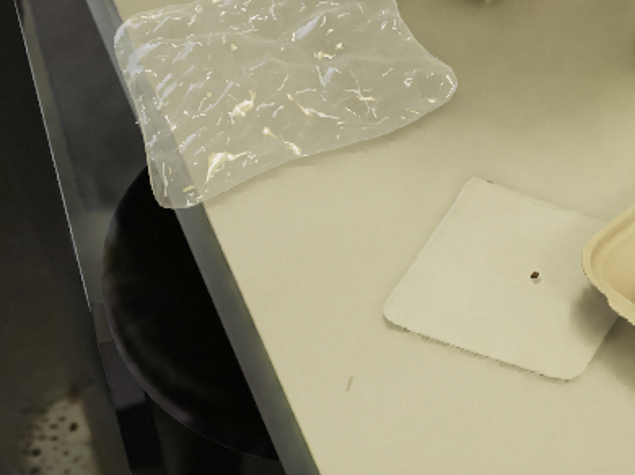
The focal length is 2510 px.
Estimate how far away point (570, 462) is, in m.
1.340
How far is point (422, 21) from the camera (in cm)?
161.4
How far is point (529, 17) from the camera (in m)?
1.613
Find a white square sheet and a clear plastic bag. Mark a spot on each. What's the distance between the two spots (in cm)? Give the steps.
White square sheet: at (466, 259), depth ≈ 145.1 cm
Clear plastic bag: at (212, 74), depth ≈ 153.8 cm
Difference across the image ≈ 19.0 cm
Depth difference = 153.8 - 145.1 = 8.7 cm
Distance = √(difference across the image² + depth difference²) = √(19.0² + 8.7²) = 20.9 cm
